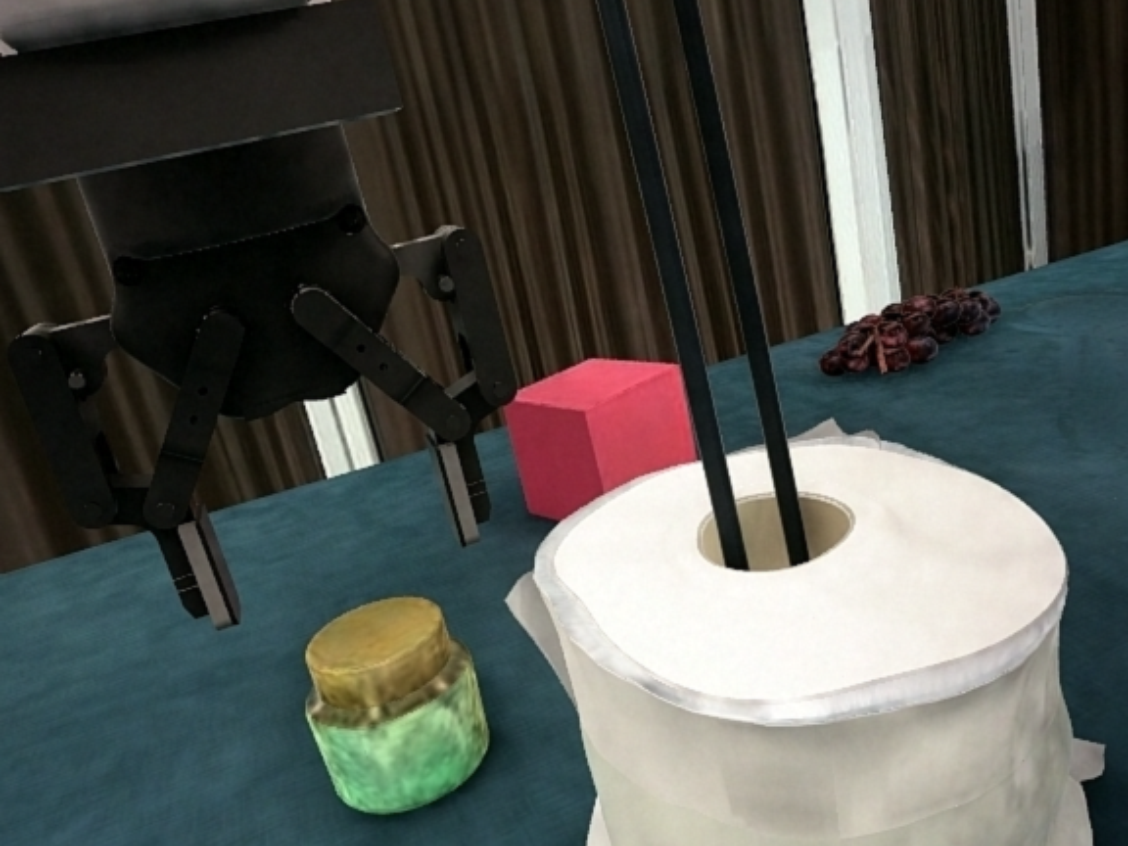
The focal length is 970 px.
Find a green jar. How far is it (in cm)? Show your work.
Position in the image: (412, 733)
Edge pixels: (325, 760), (481, 704)
Apparent size = √((481 - 325)² + (760 - 704)²) = 166 px
Physical size ≈ 5.4 cm
Distance = focal length · physical size / apparent size = 970 · 5.4 / 166 = 31.6 cm
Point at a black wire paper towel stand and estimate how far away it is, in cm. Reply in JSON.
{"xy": [639, 149], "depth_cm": 20.8}
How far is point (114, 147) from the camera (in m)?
0.208
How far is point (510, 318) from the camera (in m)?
0.976
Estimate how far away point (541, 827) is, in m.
0.305
